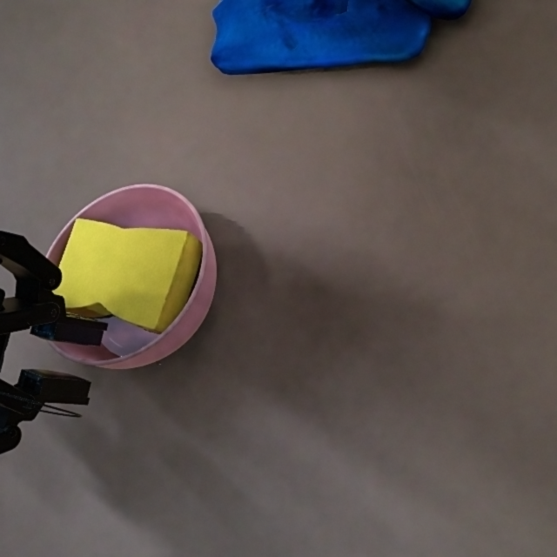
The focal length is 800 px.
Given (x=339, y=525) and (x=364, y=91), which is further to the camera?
(x=364, y=91)

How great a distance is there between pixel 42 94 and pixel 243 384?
380 millimetres

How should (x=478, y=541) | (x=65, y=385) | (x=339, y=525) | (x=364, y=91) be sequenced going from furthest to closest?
(x=364, y=91) → (x=65, y=385) → (x=339, y=525) → (x=478, y=541)

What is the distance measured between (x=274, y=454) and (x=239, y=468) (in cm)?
2.5

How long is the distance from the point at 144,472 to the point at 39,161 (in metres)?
0.317

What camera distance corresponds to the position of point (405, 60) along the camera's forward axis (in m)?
0.590

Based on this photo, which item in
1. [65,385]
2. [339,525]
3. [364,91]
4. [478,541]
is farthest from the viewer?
[364,91]

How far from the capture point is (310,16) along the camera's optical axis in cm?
62.3

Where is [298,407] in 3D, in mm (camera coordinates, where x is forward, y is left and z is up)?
(512, -13, -83)

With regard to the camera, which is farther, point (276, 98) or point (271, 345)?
point (276, 98)

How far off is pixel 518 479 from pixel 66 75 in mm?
542

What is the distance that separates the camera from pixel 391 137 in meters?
0.573

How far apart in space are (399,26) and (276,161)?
0.135m

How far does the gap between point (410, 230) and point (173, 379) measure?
19.3cm

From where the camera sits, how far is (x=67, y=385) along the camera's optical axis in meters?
0.509

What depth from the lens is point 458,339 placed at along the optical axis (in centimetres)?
48.9

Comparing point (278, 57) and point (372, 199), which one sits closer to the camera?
point (372, 199)

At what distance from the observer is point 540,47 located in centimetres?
55.5

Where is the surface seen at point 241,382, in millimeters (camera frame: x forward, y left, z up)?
(536, 25, -70)

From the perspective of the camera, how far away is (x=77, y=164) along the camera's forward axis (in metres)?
0.691

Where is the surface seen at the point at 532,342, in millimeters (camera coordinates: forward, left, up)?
(471, -149, -38)

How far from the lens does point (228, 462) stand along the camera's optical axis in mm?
515

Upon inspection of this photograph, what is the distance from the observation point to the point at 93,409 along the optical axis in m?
0.575
